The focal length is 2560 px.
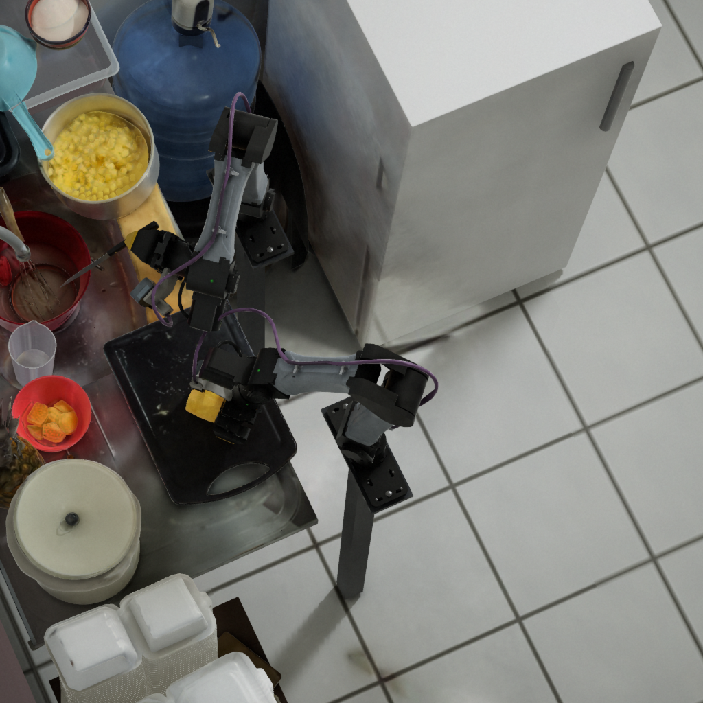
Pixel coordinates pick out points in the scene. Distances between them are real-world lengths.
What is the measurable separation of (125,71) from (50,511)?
108.0 centimetres

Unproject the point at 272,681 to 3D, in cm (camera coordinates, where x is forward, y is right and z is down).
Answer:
(468.4, -14.4, 60.3)

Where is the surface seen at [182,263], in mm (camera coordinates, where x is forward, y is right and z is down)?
(4342, -286, -148)

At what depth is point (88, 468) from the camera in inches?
167.24

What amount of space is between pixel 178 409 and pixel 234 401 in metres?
0.150

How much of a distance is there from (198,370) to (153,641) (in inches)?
19.80

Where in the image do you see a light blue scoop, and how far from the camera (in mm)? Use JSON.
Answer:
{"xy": [23, 73], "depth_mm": 4563}

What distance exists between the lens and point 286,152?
5.286 m

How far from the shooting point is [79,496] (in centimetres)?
422.9

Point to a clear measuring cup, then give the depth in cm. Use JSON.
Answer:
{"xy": [34, 340], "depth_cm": 459.9}

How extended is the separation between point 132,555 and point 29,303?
2.046 ft

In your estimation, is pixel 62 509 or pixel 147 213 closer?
pixel 62 509

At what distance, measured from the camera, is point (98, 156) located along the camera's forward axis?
4632 mm

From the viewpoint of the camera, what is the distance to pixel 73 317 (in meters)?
4.697

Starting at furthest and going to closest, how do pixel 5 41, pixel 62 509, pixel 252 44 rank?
pixel 252 44, pixel 5 41, pixel 62 509

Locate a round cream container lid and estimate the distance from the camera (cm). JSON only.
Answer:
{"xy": [74, 504], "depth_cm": 422.5}

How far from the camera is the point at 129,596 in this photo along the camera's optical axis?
4.238 m

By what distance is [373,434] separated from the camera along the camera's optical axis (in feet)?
14.106

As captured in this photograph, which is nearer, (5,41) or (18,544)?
(18,544)

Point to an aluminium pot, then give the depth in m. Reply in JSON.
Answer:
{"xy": [71, 107], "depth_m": 4.608}

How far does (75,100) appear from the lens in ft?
15.073
